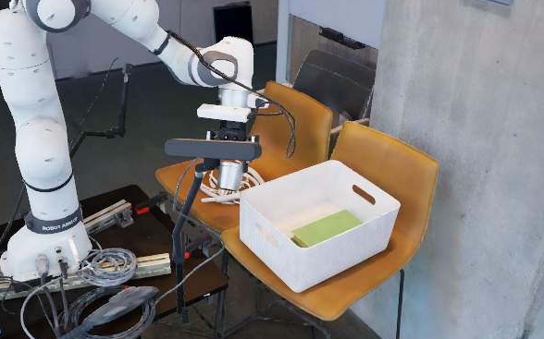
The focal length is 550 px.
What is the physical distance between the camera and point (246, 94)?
4.645 ft

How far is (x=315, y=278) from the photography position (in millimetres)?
1463

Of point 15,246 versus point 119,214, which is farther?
point 119,214

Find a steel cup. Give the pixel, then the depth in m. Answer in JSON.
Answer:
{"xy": [227, 171], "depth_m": 1.450}

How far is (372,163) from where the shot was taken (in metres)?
1.706

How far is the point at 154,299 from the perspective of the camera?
1.392 meters

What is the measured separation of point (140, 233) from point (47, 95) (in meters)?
0.552

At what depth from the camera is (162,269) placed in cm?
146.1

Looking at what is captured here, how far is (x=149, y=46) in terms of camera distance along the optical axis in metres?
1.348

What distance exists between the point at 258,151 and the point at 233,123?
1.706 ft

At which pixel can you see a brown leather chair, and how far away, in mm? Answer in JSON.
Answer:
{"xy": [335, 294], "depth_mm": 1441}

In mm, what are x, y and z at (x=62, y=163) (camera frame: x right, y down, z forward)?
(-462, -14, 1210)

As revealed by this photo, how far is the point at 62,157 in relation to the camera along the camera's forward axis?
1.206 meters

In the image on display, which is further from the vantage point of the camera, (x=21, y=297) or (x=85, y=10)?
(x=21, y=297)

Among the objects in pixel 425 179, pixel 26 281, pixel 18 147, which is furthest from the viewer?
pixel 425 179

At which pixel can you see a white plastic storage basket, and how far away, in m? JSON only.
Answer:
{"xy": [307, 189], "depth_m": 1.724}

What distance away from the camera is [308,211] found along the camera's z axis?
1.753 metres

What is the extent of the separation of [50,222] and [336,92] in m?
1.719

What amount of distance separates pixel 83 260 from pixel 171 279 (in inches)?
9.05

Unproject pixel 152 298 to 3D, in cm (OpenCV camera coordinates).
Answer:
(-30.0, 32.5, 137.9)
